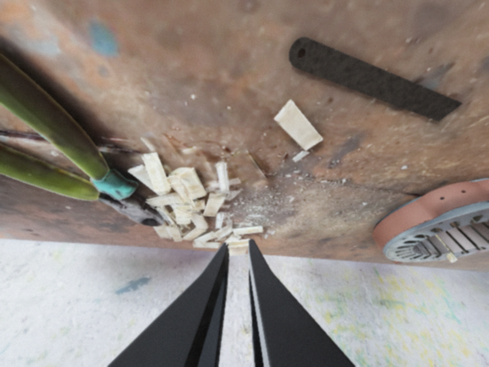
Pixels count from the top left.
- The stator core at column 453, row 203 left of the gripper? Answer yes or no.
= no
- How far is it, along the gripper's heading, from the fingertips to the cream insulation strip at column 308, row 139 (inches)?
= 1.6
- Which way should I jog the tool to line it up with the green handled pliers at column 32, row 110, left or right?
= left
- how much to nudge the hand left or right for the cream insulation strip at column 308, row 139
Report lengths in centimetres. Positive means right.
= 4.9
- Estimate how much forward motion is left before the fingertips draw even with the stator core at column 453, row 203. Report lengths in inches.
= 1.8
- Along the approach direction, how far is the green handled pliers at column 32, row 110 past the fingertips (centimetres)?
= 1.7
